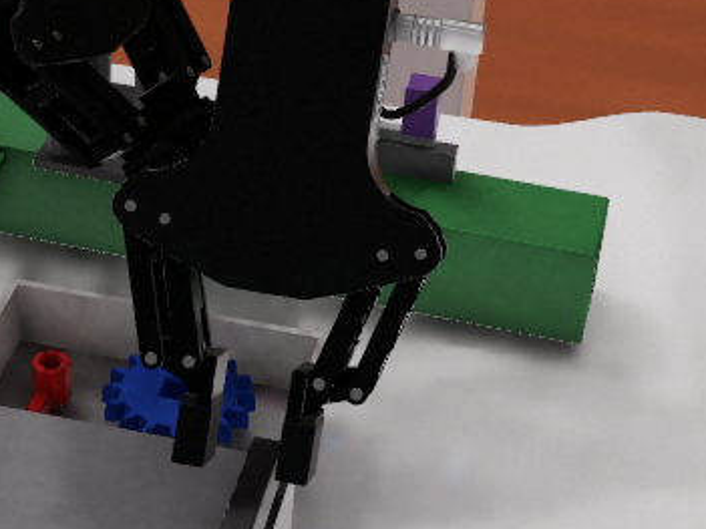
Is the spot at pixel (226, 161) out past 900 mm from the camera? Yes or no?
no
Distance of the spot at pixel (355, 322) from the lens (millimetres)? Number only.
536
Estimate, in the real 3D scene, the distance from the spot at pixel (355, 322) to the spot at pixel (612, 258). Report lengths in millimetres. Number only.
239
Can you estimate how far the spot at pixel (99, 513) is from the spot at pixel (226, 161) (millimetres)? Number only.
111
hey which is further back, the spot at pixel (612, 258) or the spot at pixel (628, 489)
spot at pixel (612, 258)
Depth to the spot at pixel (99, 513), please. Report lengths in millimetres. Number only.
567
